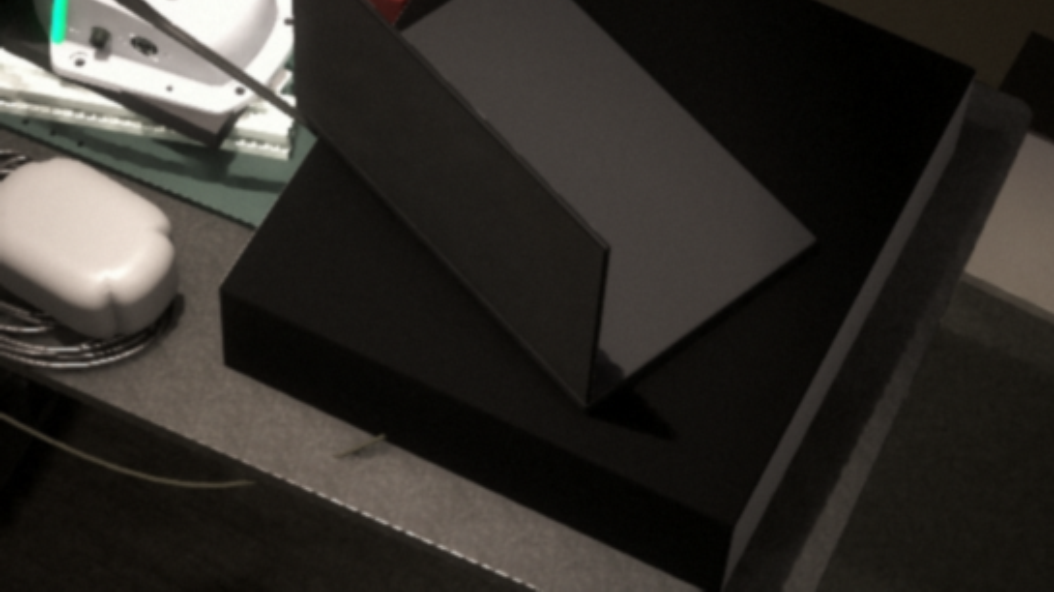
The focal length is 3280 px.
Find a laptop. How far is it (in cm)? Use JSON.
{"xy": [507, 76], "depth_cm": 261.5}
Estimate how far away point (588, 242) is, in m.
2.287
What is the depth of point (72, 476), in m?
3.397
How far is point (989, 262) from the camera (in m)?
3.627
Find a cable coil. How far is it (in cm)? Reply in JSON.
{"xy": [33, 318], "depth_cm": 260.7}
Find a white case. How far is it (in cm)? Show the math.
Pixel: (89, 279)
Opposite edges: (44, 311), (120, 185)
Size in the image = sqrt((120 - 44)**2 + (311 - 185)**2) = 147 px
Actual size ~ 11.5 cm
Distance = focal length * actual size / size in the image = 3280 * 11.5 / 147 = 256.6 cm
